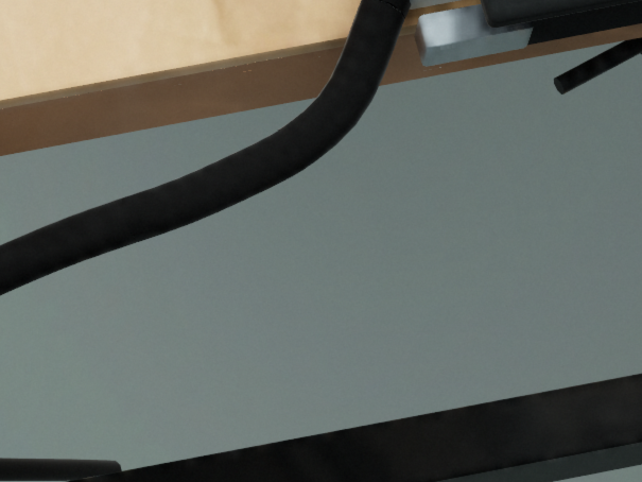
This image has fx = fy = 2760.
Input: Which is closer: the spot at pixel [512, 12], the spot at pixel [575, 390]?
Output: spot at pixel [512, 12]
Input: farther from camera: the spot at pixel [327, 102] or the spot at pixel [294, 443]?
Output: spot at pixel [294, 443]
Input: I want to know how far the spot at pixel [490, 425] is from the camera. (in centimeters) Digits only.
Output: 117.1
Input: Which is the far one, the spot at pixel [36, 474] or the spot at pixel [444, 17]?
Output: spot at pixel [36, 474]
